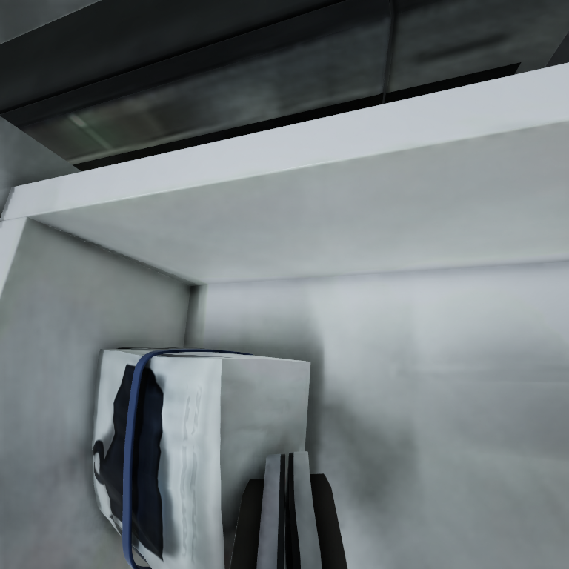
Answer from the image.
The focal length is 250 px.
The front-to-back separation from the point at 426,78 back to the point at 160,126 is 0.035 m.
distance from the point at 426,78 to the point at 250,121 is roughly 0.114 m
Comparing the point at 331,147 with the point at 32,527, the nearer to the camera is the point at 331,147.
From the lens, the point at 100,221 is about 0.101 m away.
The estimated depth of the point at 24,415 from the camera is 0.094 m.
